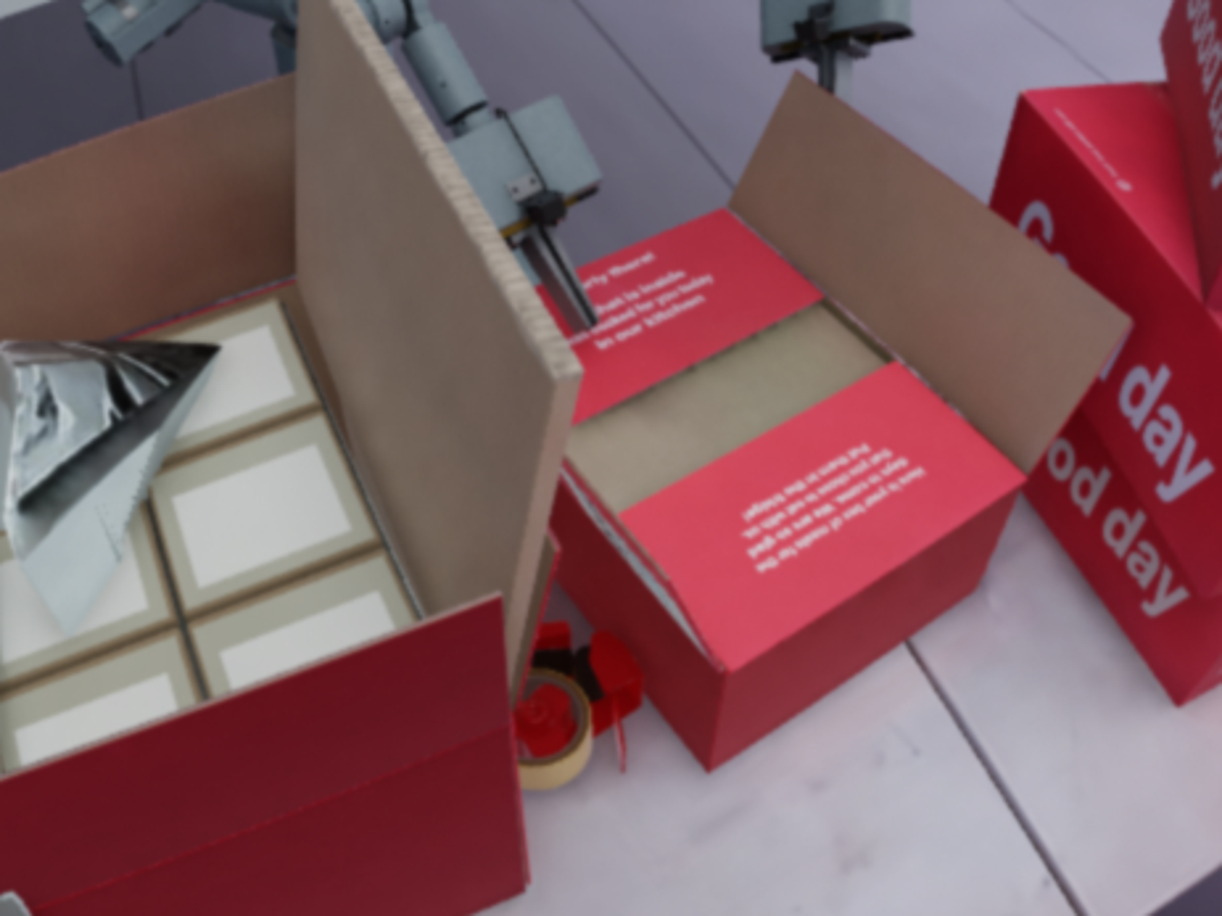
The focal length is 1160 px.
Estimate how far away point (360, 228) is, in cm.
63.4
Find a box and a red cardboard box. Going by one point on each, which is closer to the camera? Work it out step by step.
Box: pixel (159, 674), depth ~ 62.7 cm
Red cardboard box: pixel (782, 513), depth ~ 86.9 cm
Comparison: 62.7 < 86.9
Closer to the camera: box
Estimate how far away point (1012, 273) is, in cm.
89.0
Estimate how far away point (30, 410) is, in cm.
64.1
